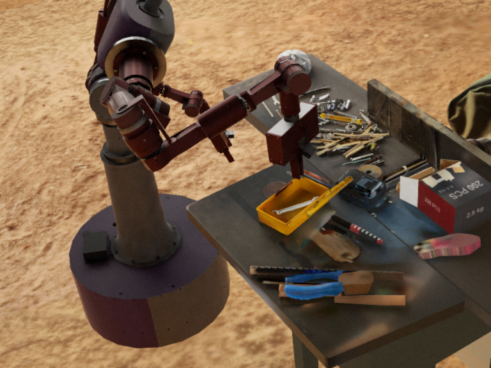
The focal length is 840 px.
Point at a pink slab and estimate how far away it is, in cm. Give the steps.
Location: (431, 249)
Edge pixels: (413, 248), (480, 242)
Apparent span = √((480 - 413)² + (248 - 242)²) = 67 px
Real span ≈ 15.8 cm
Distance from the camera = focal length × real span / apparent span = 840 × 15.8 / 67 = 198.1 cm
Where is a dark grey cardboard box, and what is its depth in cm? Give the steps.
Location: (459, 189)
Edge pixels: (430, 218), (467, 166)
Apparent span = √((467 - 430)² + (218 - 166)²) = 64 px
Real span ≈ 16.0 cm
Distance from the camera = focal length × real span / apparent span = 840 × 16.0 / 64 = 210.0 cm
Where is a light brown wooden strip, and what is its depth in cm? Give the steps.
Location: (390, 299)
Edge pixels: (334, 300), (405, 300)
Apparent span = 405 - 334 = 71 px
Real span ≈ 15.8 cm
Distance from the camera = focal length × real span / apparent span = 840 × 15.8 / 71 = 186.9 cm
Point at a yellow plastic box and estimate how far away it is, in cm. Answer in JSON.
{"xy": [302, 193], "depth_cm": 222.7}
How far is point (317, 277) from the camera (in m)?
1.97
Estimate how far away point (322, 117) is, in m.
2.48
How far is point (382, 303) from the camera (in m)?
1.89
